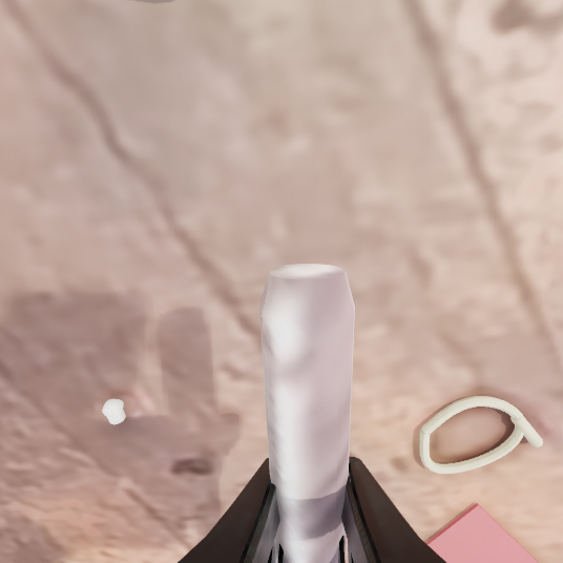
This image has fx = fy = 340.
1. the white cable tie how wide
4.7 cm
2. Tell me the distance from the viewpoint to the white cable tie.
14.7 cm
